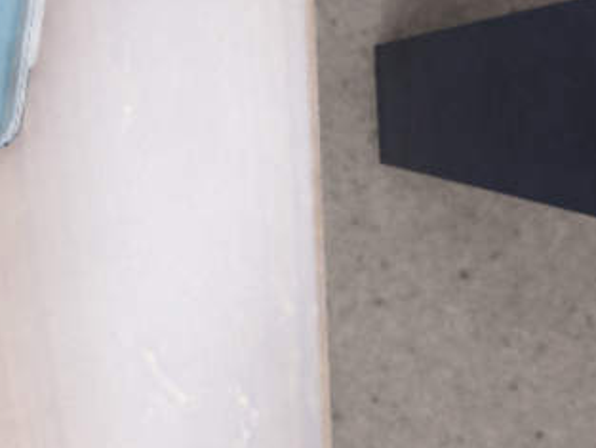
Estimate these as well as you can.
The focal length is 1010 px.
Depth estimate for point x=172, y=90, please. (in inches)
12.5 inches
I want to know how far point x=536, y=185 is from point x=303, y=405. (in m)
0.467 metres
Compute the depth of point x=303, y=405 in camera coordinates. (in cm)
33.8 centimetres
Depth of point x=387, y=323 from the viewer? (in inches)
49.1 inches
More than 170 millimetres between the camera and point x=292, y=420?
yes
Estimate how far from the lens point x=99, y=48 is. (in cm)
31.3 centimetres
